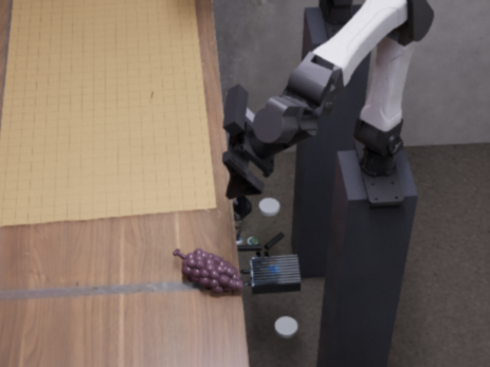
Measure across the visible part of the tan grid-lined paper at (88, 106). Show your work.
Actual span ≈ 43.9 cm
Edges: (2, 114), (204, 96)
Span in pixels = √((204 − 2)² + (114 − 96)²) = 203 px
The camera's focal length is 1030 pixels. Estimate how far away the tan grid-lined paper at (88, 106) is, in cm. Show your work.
Depth = focal length × actual span ÷ span in pixels = 1030 × 43.9 ÷ 203 = 222.7 cm
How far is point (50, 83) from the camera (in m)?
2.292
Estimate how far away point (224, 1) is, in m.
2.957
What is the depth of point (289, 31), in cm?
304.2
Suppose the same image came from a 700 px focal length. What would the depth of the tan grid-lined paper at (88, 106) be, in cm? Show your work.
Depth = focal length × actual span ÷ span in pixels = 700 × 43.9 ÷ 203 = 151.4 cm
